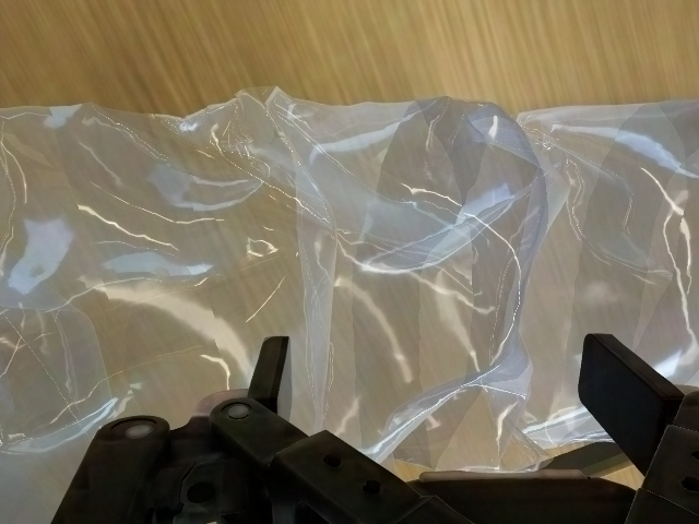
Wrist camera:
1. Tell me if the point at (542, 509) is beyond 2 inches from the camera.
Yes.
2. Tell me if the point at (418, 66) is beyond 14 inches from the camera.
No.
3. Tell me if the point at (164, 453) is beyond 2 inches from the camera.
Yes.
